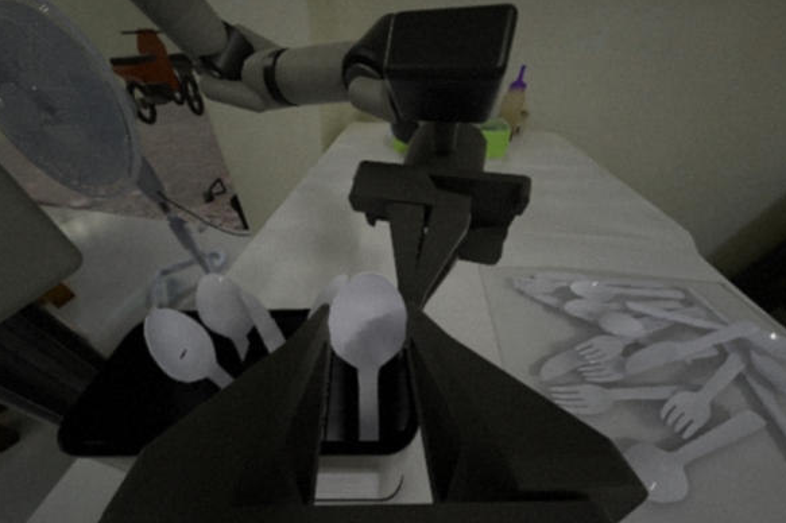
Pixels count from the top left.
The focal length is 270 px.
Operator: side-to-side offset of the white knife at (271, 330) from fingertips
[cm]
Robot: 6.1 cm to the left.
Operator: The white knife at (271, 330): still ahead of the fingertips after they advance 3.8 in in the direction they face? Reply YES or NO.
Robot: NO.
